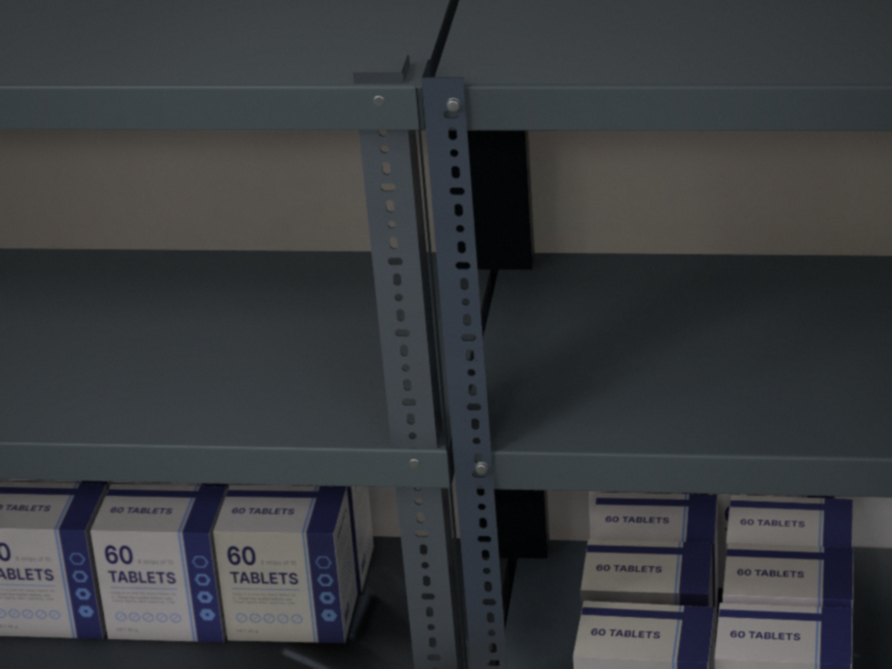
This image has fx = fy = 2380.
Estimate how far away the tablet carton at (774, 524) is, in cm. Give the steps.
Actual size ≈ 13.5 cm
Endpoints: (727, 524), (852, 524)
Size in the image = 852 - 727 = 125 px
Distance from the camera = focal length * actual size / size in the image = 2380 * 13.5 / 125 = 257.0 cm
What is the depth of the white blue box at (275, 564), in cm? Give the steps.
Actual size ≈ 16.0 cm
Endpoints: (217, 564), (353, 564)
Size in the image = 353 - 217 = 136 px
Distance from the camera = focal length * actual size / size in the image = 2380 * 16.0 / 136 = 280.0 cm
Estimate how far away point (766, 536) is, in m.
2.58
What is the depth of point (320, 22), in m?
2.24
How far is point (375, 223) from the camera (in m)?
2.18
